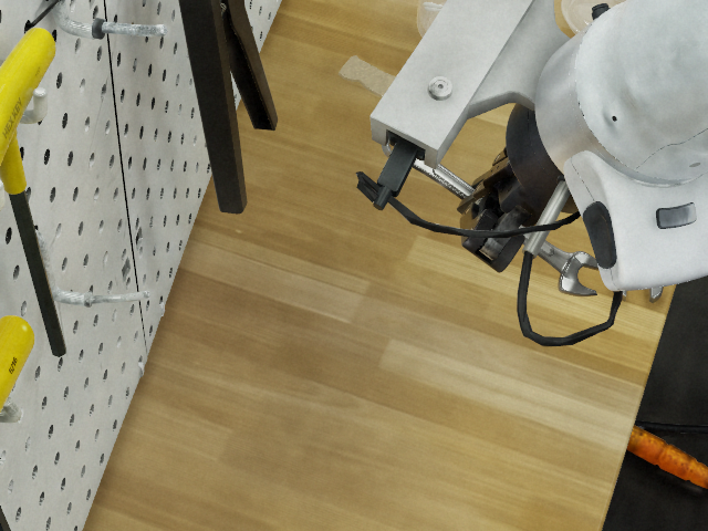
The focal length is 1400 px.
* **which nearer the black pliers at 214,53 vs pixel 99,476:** the black pliers at 214,53
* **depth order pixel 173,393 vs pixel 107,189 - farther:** pixel 173,393
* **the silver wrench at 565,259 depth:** 87.1 cm
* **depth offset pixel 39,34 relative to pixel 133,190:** -25.3 cm
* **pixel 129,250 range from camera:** 82.5 cm
